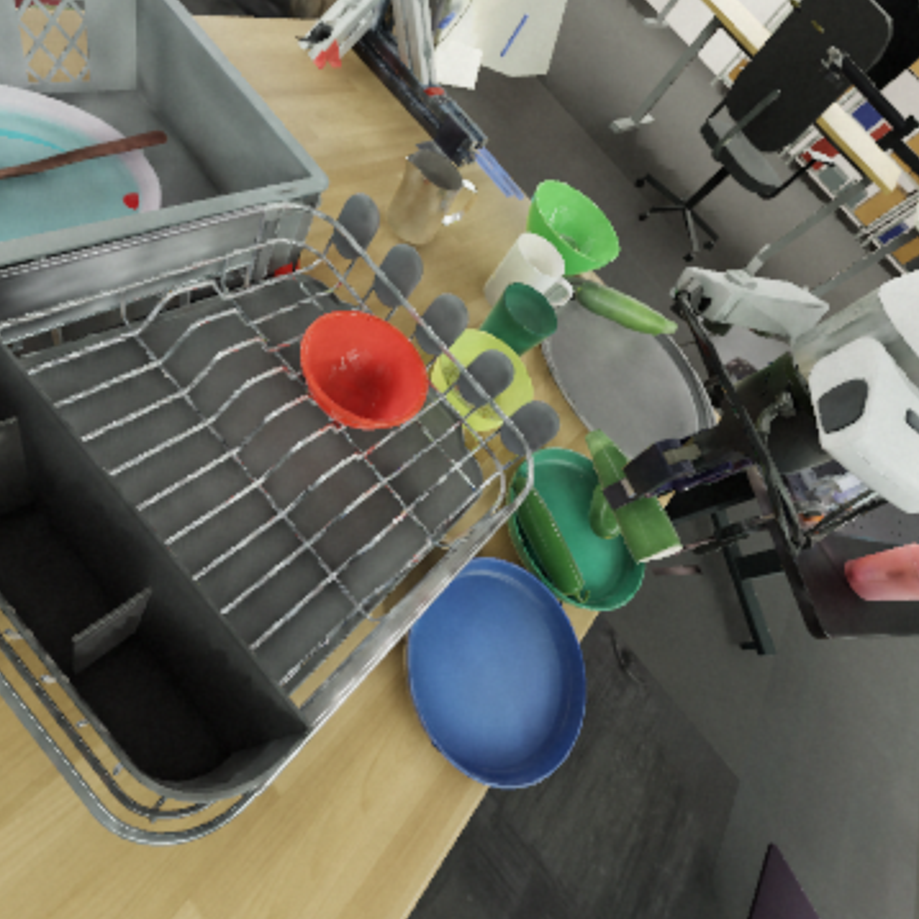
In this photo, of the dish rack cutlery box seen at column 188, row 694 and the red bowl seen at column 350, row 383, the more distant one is the red bowl.
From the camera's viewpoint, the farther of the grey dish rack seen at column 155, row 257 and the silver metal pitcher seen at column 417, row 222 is the silver metal pitcher.
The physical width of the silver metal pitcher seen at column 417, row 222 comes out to 11 centimeters.
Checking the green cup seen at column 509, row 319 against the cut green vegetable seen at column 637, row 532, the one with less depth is the cut green vegetable.
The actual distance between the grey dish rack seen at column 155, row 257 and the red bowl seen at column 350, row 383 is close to 18 centimeters.
